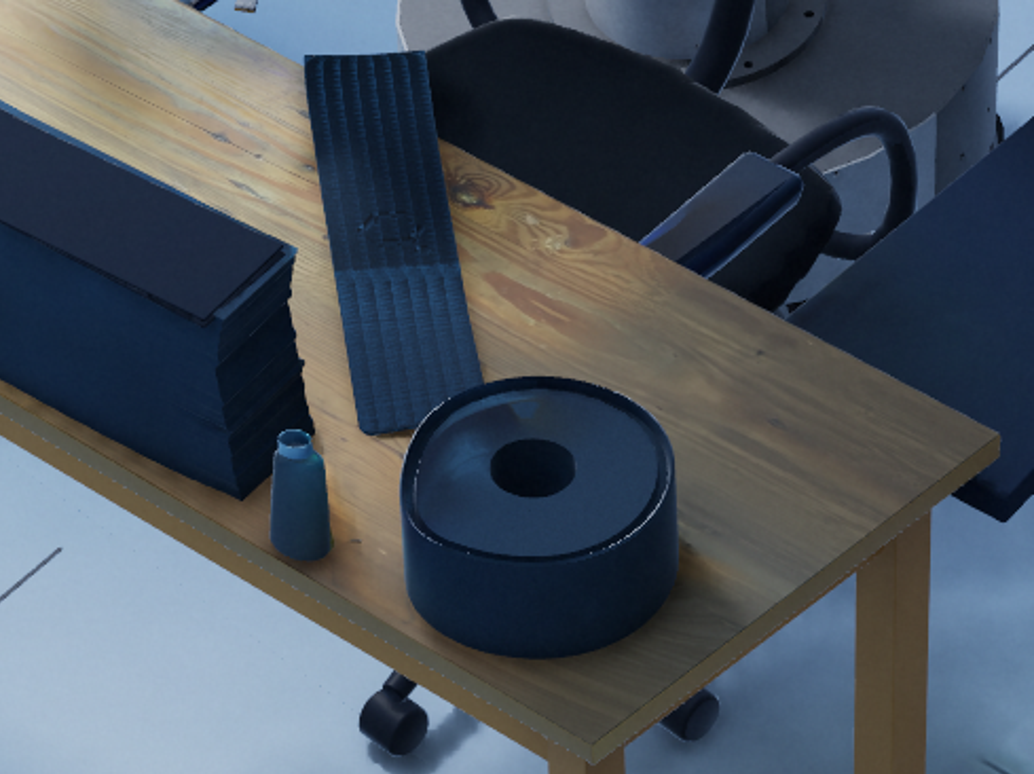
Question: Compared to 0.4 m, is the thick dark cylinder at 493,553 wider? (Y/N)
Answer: N

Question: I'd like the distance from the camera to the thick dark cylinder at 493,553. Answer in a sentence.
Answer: The range from the camera to the thick dark cylinder at 493,553 is 4.17 m.

